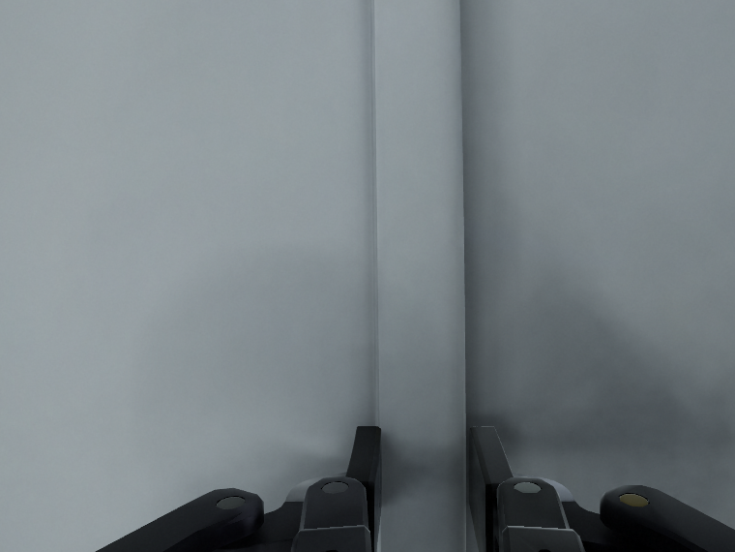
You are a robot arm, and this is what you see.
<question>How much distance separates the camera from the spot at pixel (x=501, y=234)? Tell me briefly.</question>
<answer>Around 19.2cm.</answer>
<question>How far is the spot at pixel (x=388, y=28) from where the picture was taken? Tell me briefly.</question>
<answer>Looks like 14.9cm.</answer>
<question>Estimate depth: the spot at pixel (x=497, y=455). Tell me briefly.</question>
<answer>Somewhere near 13.4cm.</answer>
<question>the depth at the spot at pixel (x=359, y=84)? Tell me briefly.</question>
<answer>About 15.5cm.</answer>
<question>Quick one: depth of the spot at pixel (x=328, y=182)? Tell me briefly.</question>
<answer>15.7cm from the camera.</answer>
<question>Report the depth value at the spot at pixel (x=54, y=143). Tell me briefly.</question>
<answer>Depth: 16.6cm.</answer>
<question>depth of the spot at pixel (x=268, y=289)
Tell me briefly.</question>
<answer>16.1cm, roughly.</answer>
